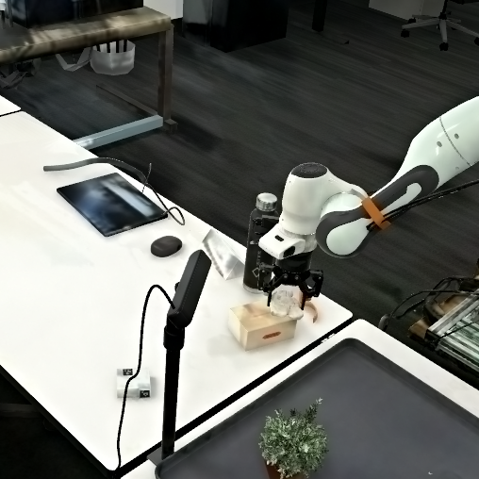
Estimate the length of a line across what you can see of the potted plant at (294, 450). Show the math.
Physical size ≈ 11.6 cm
Endpoints: (263, 459), (326, 443)
Size in the image = sqrt((326 - 263)^2 + (459 - 443)^2) = 65 px
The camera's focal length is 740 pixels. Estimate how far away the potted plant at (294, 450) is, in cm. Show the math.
Distance from the camera = focal length * physical size / size in the image = 740 * 11.6 / 65 = 132.1 cm
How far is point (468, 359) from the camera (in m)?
1.82
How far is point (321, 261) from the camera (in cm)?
330.5
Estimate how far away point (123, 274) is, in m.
1.94
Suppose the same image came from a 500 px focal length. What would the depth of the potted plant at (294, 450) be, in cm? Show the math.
Distance from the camera = focal length * physical size / size in the image = 500 * 11.6 / 65 = 89.2 cm
